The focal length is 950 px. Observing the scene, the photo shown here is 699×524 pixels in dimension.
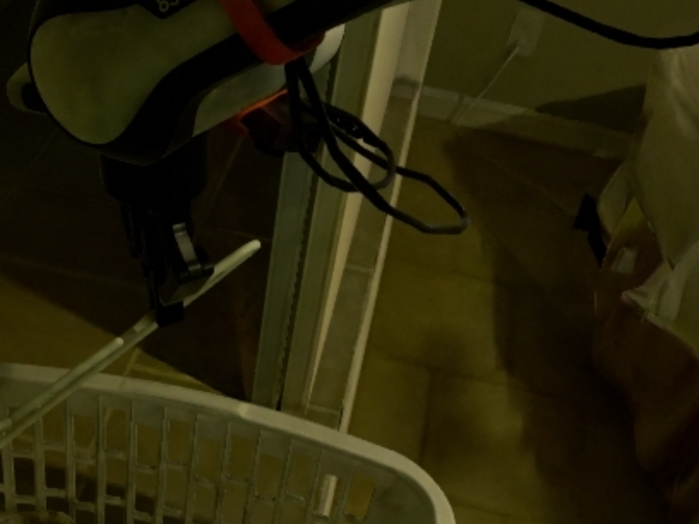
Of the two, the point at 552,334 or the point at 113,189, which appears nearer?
the point at 113,189

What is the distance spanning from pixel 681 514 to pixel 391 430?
0.540 meters

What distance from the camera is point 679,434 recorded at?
1634 millimetres

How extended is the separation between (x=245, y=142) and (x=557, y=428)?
82.4 cm

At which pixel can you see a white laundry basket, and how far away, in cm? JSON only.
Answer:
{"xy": [408, 523], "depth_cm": 95.4}

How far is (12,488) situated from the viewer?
1.039m

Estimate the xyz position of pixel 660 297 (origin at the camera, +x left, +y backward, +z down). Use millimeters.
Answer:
(-522, -1592, 59)

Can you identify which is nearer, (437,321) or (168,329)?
(168,329)

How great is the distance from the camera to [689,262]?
158.4 cm

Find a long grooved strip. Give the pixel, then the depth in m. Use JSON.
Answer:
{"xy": [312, 312], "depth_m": 1.155}

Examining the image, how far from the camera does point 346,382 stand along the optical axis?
53.42 inches

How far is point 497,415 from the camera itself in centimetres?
187.5

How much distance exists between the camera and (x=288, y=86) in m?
0.424

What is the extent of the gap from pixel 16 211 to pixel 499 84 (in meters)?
1.458

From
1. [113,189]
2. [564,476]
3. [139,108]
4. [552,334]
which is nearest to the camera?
[139,108]

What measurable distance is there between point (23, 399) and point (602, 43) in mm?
1904

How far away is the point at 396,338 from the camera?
1991 mm

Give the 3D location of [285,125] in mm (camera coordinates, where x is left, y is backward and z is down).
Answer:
(42, -626, -89)

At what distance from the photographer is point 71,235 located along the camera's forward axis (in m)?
1.497

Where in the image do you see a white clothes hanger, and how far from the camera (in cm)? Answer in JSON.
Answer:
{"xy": [5, 423], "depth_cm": 70.8}
